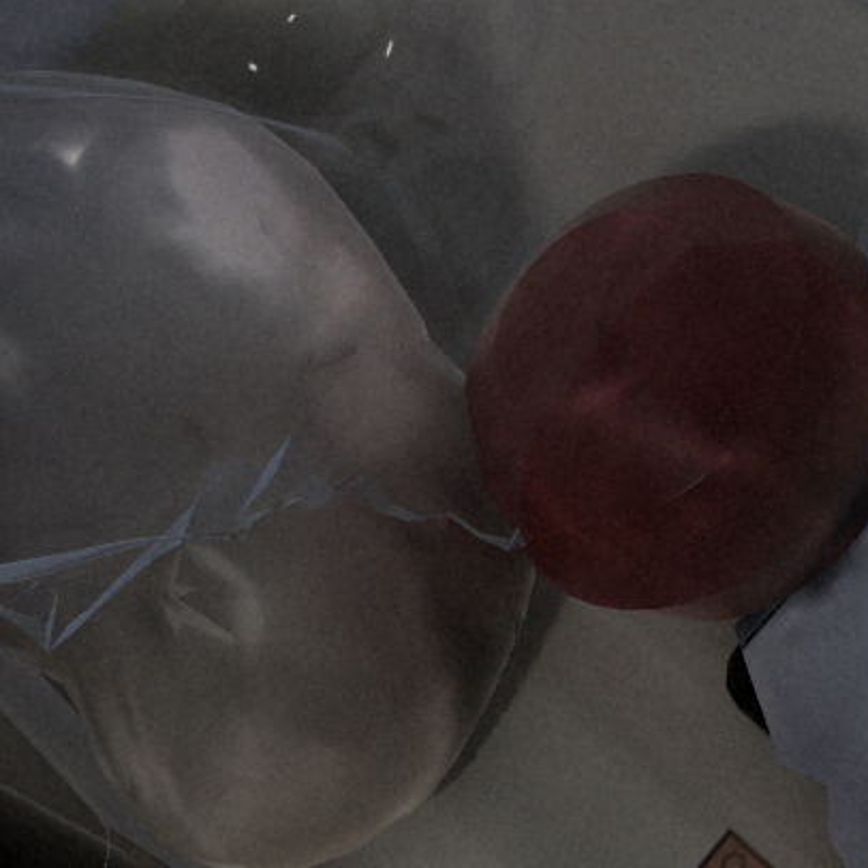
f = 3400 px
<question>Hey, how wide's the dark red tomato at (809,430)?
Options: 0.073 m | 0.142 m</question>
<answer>0.073 m</answer>
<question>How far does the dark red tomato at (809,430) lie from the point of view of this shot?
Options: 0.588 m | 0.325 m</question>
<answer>0.588 m</answer>
